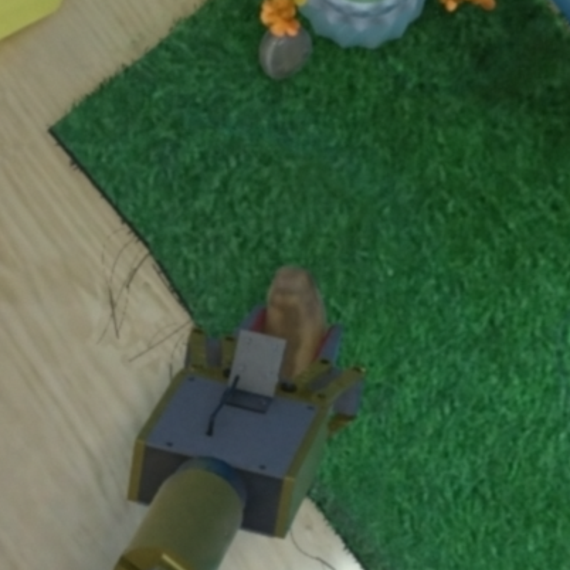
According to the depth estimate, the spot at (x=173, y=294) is 5.8ft from the camera.
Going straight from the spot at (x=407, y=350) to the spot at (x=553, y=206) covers 0.5ft.
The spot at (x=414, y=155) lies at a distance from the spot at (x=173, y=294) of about 0.6ft.
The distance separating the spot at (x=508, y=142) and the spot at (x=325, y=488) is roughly 0.9ft.
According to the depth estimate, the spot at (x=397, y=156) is 5.9ft from the camera.
